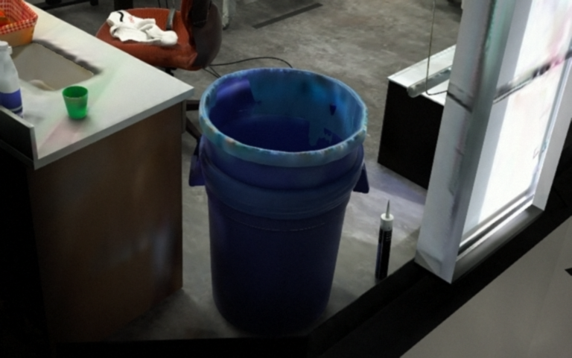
what depth is the blue trash bin seen at [260, 123] at
Measure in cm.
Somewhere near 307 centimetres.
Tell me the distance between the camera and the white cloth seen at [123, 23]. Measure in cm.
I'd estimate 388 centimetres.
Is the slim tube seen at [383, 256] less than 170 centimetres from the camera?
No
distance camera the green cup seen at [76, 107]
Measure in cm.
253 centimetres.
What distance separates pixel [542, 219] from the camera? Measure in cm.
Depth: 377 centimetres.
